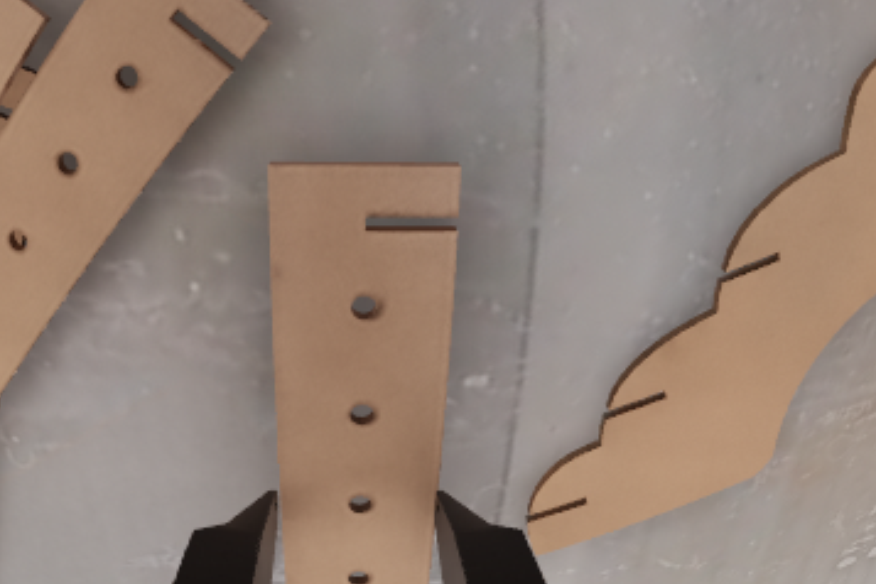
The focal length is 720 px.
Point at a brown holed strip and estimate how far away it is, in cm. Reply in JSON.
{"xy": [337, 462], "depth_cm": 14.3}
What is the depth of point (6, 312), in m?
0.16
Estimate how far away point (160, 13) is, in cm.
13.8
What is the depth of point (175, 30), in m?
0.14
